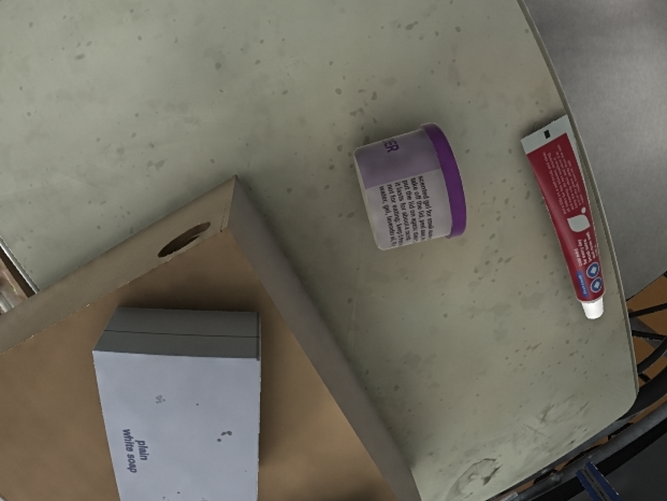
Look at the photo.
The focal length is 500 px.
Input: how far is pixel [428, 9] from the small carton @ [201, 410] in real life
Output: 23.7 centimeters or so.
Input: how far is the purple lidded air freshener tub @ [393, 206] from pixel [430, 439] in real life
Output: 22.1 centimeters or so.
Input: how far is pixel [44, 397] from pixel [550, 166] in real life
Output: 31.0 centimeters or so.
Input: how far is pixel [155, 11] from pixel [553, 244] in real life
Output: 29.3 centimeters or so.
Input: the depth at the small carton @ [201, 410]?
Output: It's roughly 16.4 centimeters from the lens.
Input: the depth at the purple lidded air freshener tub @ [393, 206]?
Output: It's 23.7 centimeters away.
